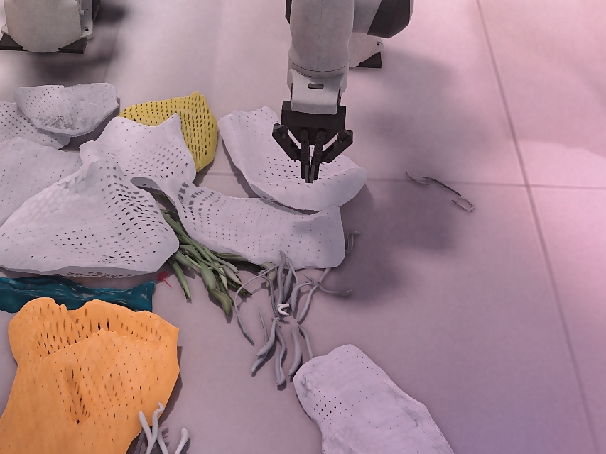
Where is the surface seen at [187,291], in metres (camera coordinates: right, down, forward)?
(-0.177, 0.098, 1.331)

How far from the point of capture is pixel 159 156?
4.987 ft

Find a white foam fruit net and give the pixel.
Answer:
(394, 399)

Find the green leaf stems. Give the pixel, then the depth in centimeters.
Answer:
(209, 272), 135.2 centimeters

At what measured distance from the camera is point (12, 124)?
5.282ft

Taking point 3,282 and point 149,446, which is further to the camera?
point 3,282

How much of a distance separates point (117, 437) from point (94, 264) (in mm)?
301

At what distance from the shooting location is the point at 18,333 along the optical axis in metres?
1.242

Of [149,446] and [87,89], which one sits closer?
[149,446]

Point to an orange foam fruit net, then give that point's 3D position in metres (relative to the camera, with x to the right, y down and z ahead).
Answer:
[49,416], at (-0.329, 0.247, 1.133)

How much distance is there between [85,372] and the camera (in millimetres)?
1190

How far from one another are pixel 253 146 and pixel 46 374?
1.858 feet

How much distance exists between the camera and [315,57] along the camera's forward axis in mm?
1202

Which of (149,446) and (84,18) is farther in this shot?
(84,18)

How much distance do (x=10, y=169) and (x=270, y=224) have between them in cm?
45.6

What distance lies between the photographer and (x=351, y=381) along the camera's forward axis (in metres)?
1.206

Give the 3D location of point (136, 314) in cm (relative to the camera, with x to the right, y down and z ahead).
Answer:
(-24.1, 12.7, 126.2)

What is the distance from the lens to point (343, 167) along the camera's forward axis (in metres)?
1.525

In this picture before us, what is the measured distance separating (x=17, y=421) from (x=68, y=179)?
45.1 centimetres

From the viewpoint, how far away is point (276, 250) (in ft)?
4.537
